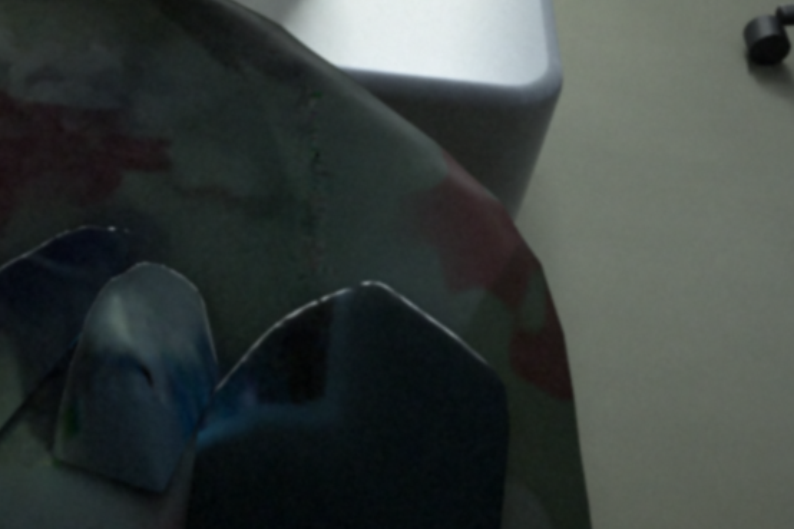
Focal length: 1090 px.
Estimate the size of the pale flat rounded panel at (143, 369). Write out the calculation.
Actual size ≈ 10.4 cm
Edge pixels: (107, 475), (177, 273)
Apparent size = √((177 - 107)² + (475 - 273)²) = 214 px
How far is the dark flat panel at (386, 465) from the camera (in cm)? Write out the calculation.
Actual size ≈ 14.0 cm
Edge pixels: (196, 445), (505, 479)
Apparent size = √((505 - 196)² + (479 - 445)²) = 311 px
Depth = focal length × actual size / apparent size = 1090 × 14.0 / 311 = 49.1 cm
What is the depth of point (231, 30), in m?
0.698
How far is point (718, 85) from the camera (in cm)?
144.0
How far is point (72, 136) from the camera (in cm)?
61.6
